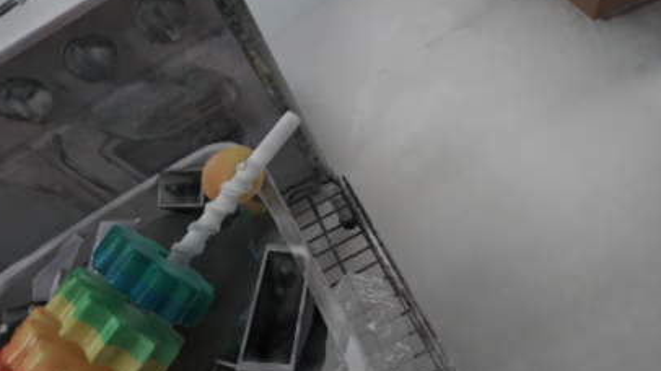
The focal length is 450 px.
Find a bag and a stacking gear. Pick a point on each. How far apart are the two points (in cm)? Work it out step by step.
Bag: pixel (386, 358), depth: about 33.9 cm
Stacking gear: pixel (101, 309), depth: about 32.2 cm
Offset in the image plane: about 21.0 cm
Depth offset = 33.9 - 32.2 = 1.7 cm
Distance = sqrt(offset in the image plane^2 + depth offset^2) = sqrt(21.0^2 + 1.7^2) = 21.1 cm
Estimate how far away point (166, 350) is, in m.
0.343
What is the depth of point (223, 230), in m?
0.469
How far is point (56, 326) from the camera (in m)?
0.344
